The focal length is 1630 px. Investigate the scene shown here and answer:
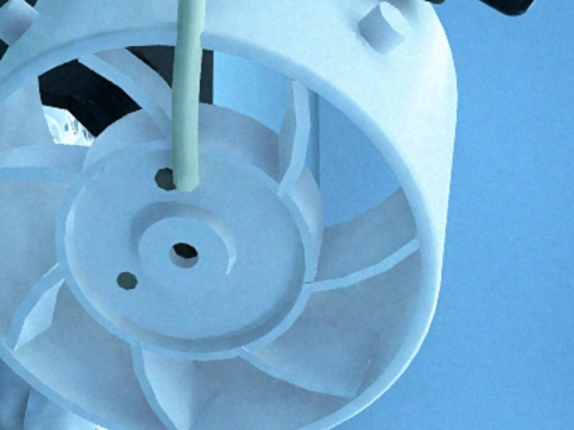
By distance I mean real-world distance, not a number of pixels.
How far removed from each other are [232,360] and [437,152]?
0.125 feet

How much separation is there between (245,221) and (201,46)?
2.0 cm

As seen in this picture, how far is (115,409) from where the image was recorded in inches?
6.83

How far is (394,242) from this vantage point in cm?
15.6

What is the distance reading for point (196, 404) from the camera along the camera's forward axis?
17.4 cm

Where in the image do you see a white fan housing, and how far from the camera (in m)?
[192, 346], 0.166 m

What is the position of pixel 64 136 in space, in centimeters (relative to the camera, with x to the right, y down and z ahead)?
(-14.7, -5.2, 107.8)

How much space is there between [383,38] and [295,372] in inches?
1.39

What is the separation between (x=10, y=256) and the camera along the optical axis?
17.6 centimetres

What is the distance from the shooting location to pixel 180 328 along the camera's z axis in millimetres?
166

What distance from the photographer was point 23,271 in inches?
7.00

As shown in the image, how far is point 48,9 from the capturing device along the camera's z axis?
16.2cm

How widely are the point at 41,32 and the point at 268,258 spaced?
0.031 meters

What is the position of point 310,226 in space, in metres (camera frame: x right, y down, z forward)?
(0.002, 0.001, 0.157)

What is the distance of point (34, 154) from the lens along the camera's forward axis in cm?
16.1
